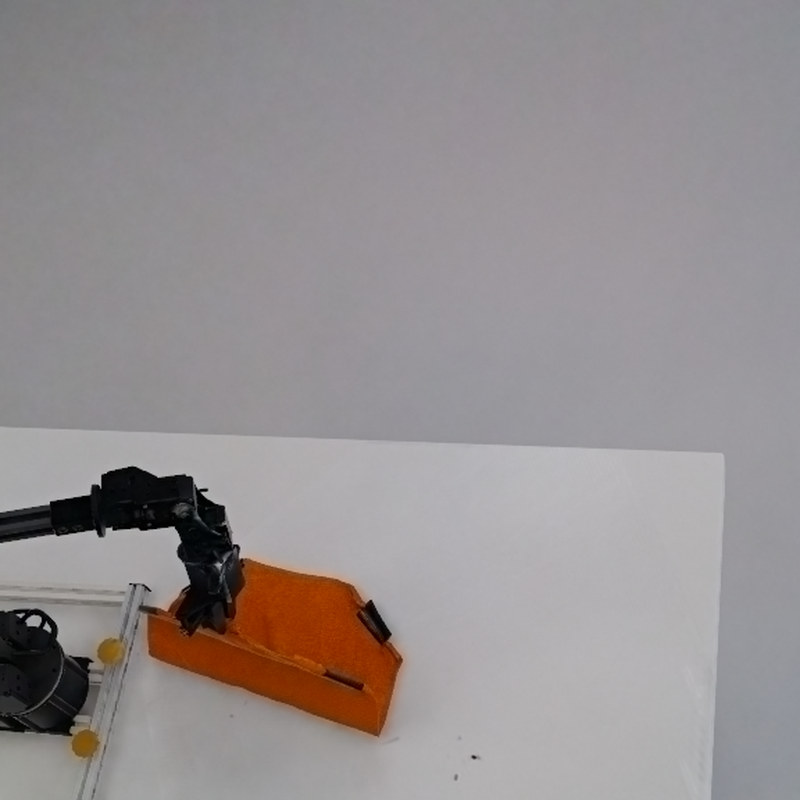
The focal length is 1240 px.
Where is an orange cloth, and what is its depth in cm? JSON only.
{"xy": [317, 638], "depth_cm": 135.7}
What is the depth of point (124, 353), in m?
2.640
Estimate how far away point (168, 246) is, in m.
2.767
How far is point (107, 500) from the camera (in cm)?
110.1
